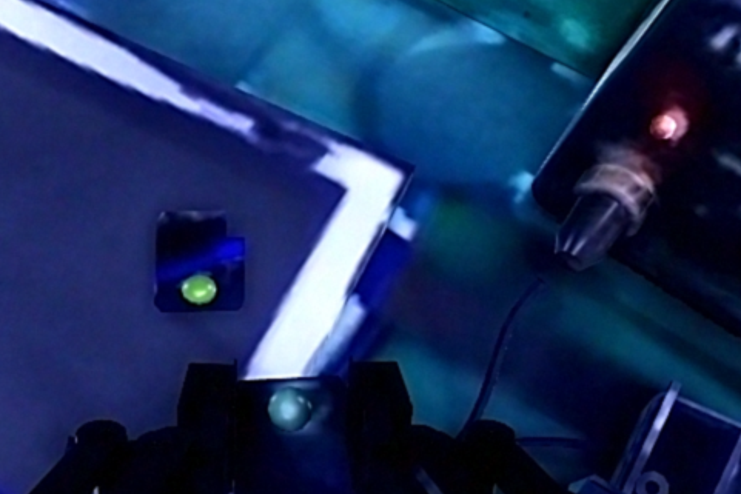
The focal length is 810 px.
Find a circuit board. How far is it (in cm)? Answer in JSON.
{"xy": [199, 251], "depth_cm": 23.1}
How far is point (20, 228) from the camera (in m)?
0.235
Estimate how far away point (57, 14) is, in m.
0.256
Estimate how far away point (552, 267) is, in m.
0.245
